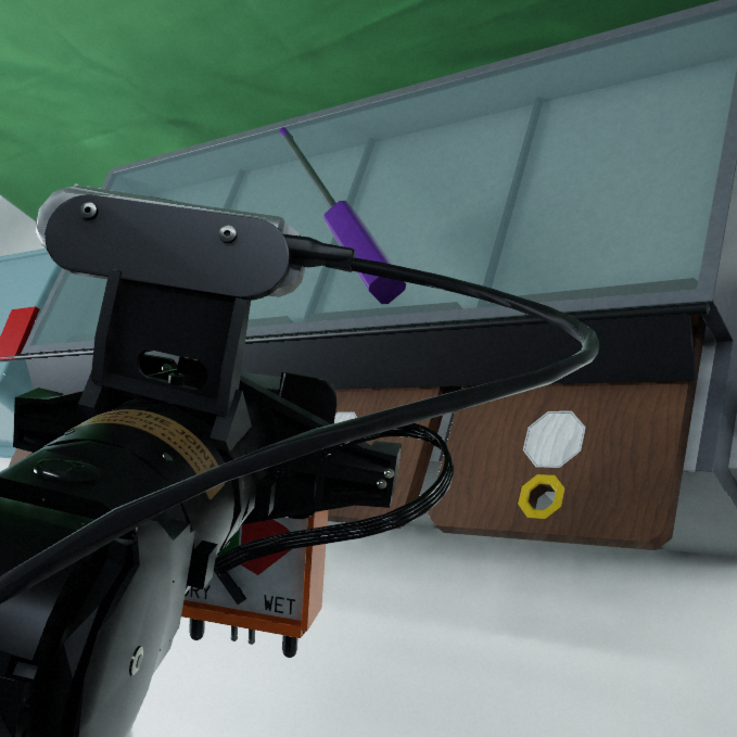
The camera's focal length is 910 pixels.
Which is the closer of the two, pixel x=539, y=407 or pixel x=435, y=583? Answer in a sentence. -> Of pixel x=539, y=407 and pixel x=435, y=583, the camera is closer to pixel x=539, y=407.
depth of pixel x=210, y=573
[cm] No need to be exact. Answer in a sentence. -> The distance between the lens and pixel x=210, y=573 is 24 cm.
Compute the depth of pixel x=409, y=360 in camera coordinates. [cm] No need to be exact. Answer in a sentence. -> Pixel x=409, y=360 is at a depth of 50 cm.
